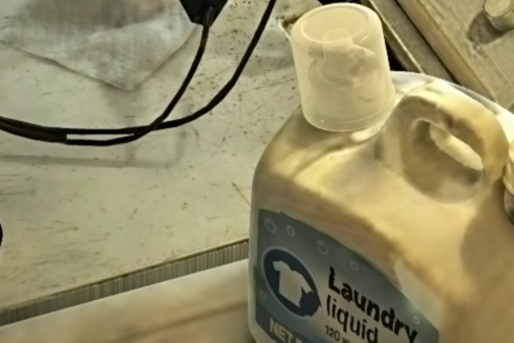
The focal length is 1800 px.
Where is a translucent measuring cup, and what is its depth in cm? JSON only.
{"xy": [344, 73], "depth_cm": 120.3}
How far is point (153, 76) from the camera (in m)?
1.686
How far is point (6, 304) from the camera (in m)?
1.440
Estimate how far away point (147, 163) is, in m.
1.590
